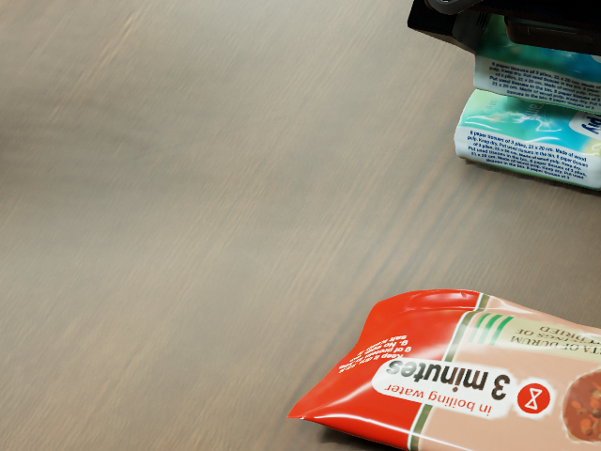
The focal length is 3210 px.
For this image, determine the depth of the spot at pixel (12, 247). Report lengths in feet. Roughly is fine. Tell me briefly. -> I'd say 5 ft.
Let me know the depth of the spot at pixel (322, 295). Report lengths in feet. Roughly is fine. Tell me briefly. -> That's 5 ft.
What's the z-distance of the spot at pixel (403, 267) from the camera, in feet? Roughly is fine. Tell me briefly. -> Around 5 ft.
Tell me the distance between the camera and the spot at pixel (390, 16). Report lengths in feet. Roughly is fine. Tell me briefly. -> It's 5 ft away.
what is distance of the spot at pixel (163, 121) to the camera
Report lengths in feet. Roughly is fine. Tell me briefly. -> The spot at pixel (163, 121) sits about 5 ft away.
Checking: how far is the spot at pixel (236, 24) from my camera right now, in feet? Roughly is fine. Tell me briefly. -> It's roughly 5 ft from the lens.
